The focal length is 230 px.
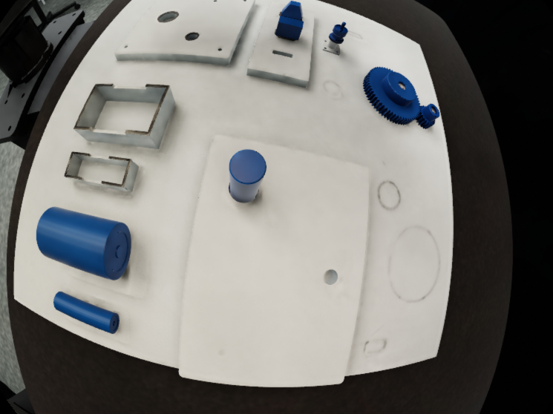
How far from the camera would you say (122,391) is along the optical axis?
0.106 m

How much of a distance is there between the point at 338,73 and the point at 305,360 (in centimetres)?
22.4

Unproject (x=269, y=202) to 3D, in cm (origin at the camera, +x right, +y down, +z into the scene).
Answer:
(-0.4, -0.3, 13.1)

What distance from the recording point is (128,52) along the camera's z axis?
13.8 centimetres

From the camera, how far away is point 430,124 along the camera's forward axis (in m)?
0.176

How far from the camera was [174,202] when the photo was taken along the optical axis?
0.443ft

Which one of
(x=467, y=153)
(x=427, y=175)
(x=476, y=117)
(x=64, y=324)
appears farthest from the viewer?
(x=476, y=117)

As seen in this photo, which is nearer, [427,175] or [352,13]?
[427,175]

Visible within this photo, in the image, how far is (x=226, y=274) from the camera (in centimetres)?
12.0

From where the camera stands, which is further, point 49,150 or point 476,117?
point 476,117

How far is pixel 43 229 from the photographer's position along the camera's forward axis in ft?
0.276

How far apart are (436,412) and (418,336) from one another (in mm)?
146

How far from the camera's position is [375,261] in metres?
0.152

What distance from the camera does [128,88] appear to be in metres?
0.124

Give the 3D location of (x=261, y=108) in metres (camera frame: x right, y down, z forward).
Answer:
(-0.011, -0.071, 0.157)

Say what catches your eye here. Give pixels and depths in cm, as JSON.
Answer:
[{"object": "blue stepped cylinder", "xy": [339, 33], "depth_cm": 15.8}, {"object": "large blue gear", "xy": [387, 93], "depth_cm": 16.8}, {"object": "thin blue rod", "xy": [99, 320], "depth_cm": 9.9}, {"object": "blue rectangular block", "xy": [295, 25], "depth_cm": 15.0}, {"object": "thick blue cylinder", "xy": [61, 228], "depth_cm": 8.8}, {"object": "blue cylindrical peg", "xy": [245, 172], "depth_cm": 9.4}]

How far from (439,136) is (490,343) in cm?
28.2

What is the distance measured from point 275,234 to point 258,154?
0.164 feet
